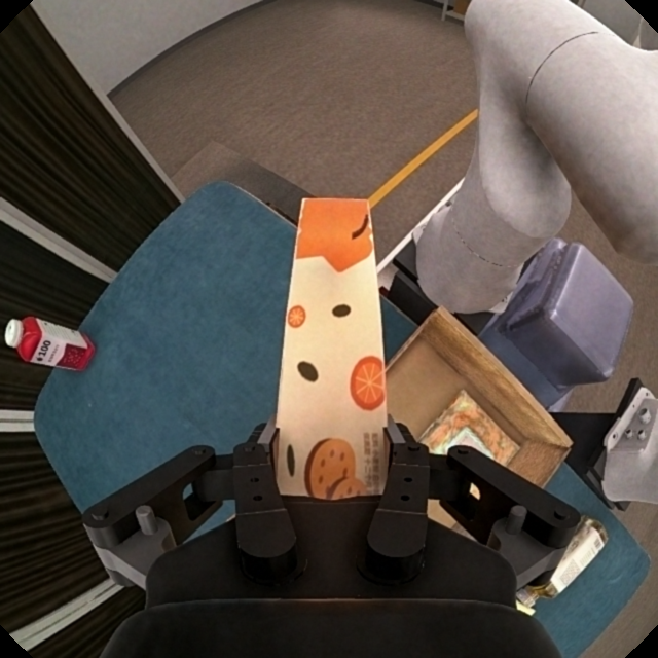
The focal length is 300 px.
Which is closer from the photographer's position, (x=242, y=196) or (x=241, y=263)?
(x=241, y=263)

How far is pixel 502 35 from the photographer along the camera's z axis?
0.111 metres

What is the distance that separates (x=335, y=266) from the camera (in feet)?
0.603

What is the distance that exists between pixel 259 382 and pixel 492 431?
0.342m

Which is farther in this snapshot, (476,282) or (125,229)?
(125,229)

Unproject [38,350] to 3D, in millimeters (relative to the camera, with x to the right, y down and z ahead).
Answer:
(-466, 34, 331)

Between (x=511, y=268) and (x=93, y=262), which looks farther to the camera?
(x=93, y=262)

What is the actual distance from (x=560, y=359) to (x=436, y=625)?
59.2cm

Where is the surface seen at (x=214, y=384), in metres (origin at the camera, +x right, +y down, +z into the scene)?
(-0.174, 0.083, 0.435)

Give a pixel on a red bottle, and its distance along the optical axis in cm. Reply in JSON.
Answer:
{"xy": [52, 336], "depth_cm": 35.4}

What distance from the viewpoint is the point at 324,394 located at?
138 millimetres

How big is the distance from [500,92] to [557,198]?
0.107m

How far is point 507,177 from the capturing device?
201mm

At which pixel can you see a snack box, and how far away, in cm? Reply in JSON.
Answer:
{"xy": [327, 259], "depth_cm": 18.7}

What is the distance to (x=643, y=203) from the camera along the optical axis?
0.080 metres

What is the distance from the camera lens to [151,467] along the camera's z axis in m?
0.411

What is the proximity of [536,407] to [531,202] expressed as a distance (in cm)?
22.9

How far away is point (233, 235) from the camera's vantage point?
48.8 centimetres

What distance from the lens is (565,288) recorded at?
40.1 cm
